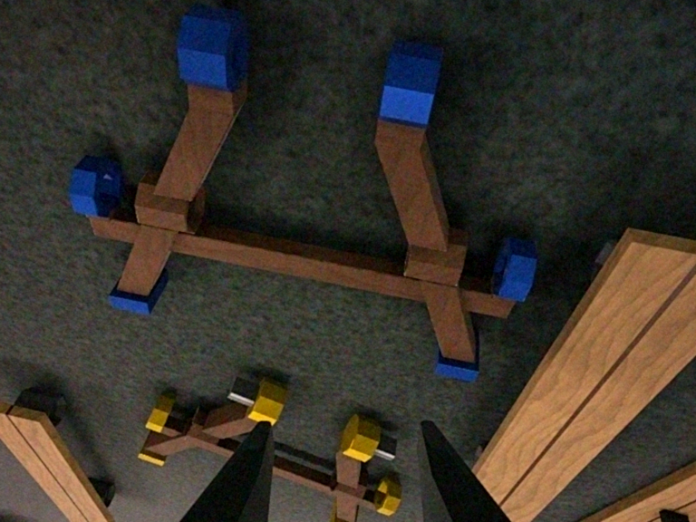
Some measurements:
[INFO] the bench at (77,499) depth (from camera) (millimeters): 319
[INFO] point (537,480) camera depth (millimeters): 194
[INFO] measured depth of the brown trestle at (211,62) (millimeters): 109
[INFO] front-most of point (427,154), point (125,150): point (427,154)
[INFO] estimated 3D distance, the brown trestle at (211,62) to the bench at (77,499) (millimeters): 309
[INFO] depth to point (68,209) (millimeters): 171
